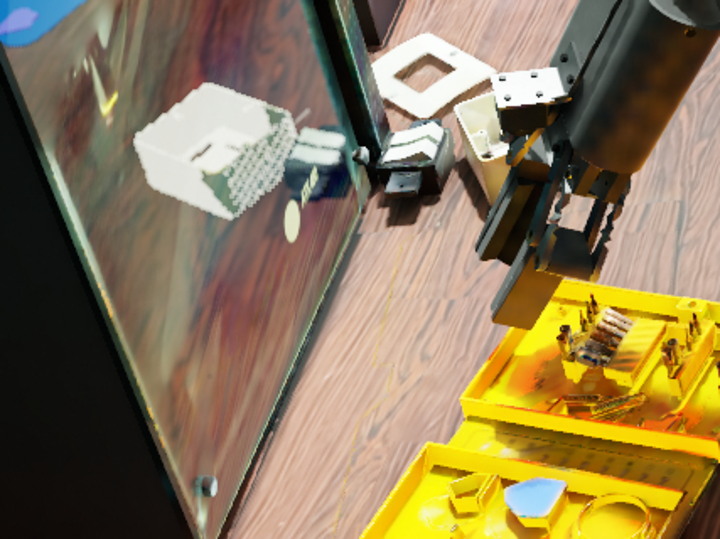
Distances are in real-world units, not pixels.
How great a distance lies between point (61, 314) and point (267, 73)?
0.770 feet

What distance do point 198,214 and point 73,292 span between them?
0.114 meters

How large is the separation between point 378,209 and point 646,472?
31.1cm

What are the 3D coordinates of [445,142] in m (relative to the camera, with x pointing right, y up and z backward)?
(0.051, 0.076, -1.594)

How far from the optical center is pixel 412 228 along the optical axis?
1574mm

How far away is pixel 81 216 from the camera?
1.251 metres

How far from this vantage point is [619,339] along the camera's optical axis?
1444mm

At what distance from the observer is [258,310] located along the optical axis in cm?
144.6

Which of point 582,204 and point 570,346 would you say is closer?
point 570,346

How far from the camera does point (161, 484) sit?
135.7 cm

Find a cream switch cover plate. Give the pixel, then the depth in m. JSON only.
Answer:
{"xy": [398, 91], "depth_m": 1.678}

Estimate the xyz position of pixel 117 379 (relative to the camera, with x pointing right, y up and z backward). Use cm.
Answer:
(-11.9, -5.4, -131.5)

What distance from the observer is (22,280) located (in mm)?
1288

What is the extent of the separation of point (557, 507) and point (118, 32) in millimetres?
321

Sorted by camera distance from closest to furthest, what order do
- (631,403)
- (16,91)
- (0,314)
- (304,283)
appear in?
(16,91) → (0,314) → (631,403) → (304,283)

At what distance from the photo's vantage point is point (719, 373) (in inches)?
53.44

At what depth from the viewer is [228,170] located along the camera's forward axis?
4.638 feet

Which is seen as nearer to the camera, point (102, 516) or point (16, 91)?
point (16, 91)

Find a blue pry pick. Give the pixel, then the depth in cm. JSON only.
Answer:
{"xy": [531, 502], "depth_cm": 133.9}

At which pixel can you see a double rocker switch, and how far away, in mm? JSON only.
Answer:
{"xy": [415, 159], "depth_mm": 1583}
